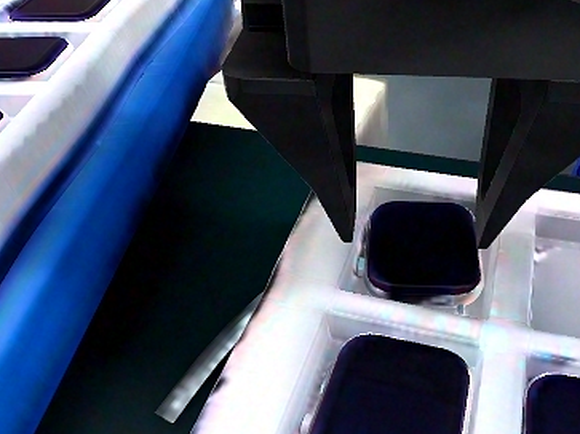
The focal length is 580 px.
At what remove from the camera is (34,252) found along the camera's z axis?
0.203 metres

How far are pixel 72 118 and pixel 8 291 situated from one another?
0.072 meters

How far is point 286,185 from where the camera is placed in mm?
297

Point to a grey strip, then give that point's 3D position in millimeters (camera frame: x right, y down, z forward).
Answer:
(237,326), at (-19, 42, 230)

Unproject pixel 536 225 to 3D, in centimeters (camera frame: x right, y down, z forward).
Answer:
(8.7, 0.3, 19.6)

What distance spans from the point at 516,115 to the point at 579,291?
0.062 meters

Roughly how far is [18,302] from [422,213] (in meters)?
0.129

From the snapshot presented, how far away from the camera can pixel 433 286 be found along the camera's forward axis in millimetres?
173

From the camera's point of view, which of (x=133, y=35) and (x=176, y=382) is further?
(x=133, y=35)

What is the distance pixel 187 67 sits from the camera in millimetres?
311

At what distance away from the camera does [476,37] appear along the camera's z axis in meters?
0.105

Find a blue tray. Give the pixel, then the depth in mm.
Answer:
[21,323], 183 mm

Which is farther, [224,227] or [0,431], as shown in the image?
[224,227]

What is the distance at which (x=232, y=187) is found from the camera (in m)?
0.301

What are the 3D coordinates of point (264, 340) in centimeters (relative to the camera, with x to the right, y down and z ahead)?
(-0.7, 3.4, 16.5)

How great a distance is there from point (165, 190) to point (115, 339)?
0.294ft

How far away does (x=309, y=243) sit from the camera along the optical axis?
0.631 ft

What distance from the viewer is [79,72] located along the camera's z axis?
242 mm
